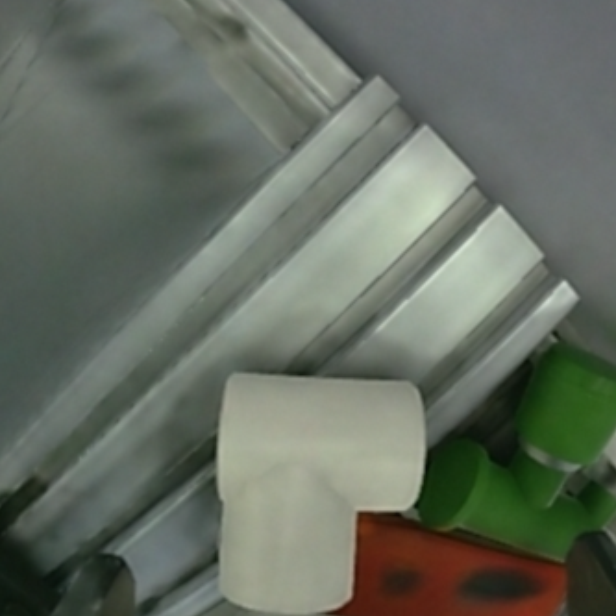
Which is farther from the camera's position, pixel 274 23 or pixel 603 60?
pixel 274 23

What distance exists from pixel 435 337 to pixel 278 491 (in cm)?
6.1

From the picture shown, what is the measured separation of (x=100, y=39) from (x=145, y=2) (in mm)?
16

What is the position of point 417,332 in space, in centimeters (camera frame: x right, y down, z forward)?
(3.0, 0.7, 14.7)

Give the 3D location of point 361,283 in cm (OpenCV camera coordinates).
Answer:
(1.4, -0.6, 14.4)

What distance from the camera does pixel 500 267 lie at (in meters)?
0.143

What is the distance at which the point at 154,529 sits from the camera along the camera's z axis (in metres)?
0.163

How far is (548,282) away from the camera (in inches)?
5.96

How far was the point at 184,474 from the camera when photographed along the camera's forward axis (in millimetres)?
168

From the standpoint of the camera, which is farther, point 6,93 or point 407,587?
point 407,587

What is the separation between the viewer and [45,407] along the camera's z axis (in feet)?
0.503

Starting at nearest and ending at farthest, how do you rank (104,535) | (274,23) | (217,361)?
(274,23)
(217,361)
(104,535)

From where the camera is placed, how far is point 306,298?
0.475 ft

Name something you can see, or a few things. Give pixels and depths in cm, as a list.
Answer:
- white pipe fitting [330,435]: 12.0 cm
- green pipe fitting [518,509]: 15.2 cm

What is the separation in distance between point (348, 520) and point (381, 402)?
3.0 cm

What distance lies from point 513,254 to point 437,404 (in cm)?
4.8

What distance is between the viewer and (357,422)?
4.79 inches

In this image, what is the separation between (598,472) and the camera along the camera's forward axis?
177 millimetres
